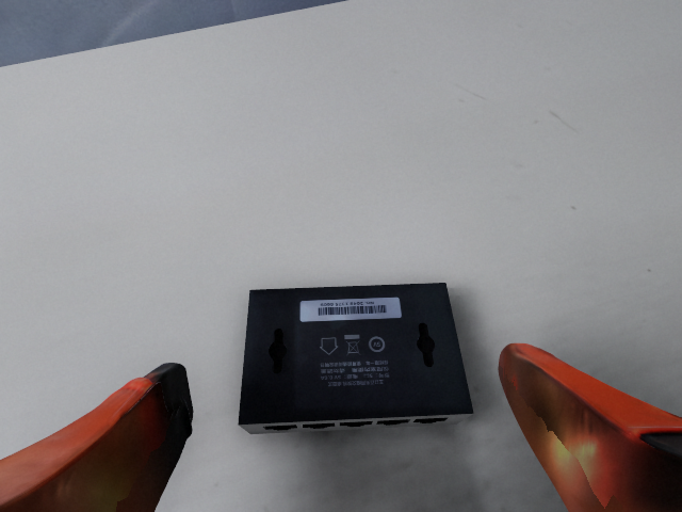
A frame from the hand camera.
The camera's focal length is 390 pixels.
Question: Depth to the spot at pixel (112, 310), please. In cm, please.
Answer: 18.1 centimeters

Question: Is the black network box located at (326, 347) further away from the camera than the spot at pixel (70, 302)? True or false?
Answer: false

Question: Depth reading at the spot at pixel (489, 226)? In cm, please.
Answer: 20.8 centimeters

Question: From this vantage point, how far off is the spot at pixel (240, 42)? In cm, please.
Answer: 30.0 centimeters

Question: How far are the spot at pixel (70, 302) and the black network box located at (326, 347) from each other? In cm, please.
Answer: 12.7 centimeters

Question: Which lies at a shorter distance from the camera: the spot at pixel (129, 196) or the spot at pixel (131, 427)?
Answer: the spot at pixel (131, 427)

Question: The spot at pixel (584, 2) is how far from the camera? In cm, please.
Answer: 33.6 centimeters

